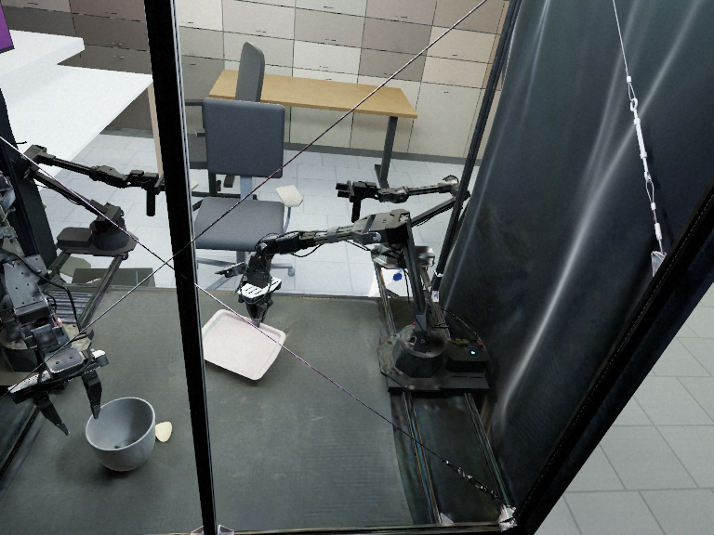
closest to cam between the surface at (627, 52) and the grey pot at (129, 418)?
the surface at (627, 52)

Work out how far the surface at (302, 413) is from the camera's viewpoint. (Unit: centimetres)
approx. 111.5 centimeters

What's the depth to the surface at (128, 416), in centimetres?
approx. 98.5 centimeters

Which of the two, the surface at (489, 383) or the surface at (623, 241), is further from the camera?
the surface at (489, 383)

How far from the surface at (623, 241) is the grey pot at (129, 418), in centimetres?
approx. 100.4 centimeters

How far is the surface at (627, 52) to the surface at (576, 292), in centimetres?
approx. 41.4 centimeters

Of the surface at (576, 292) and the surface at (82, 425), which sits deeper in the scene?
the surface at (82, 425)

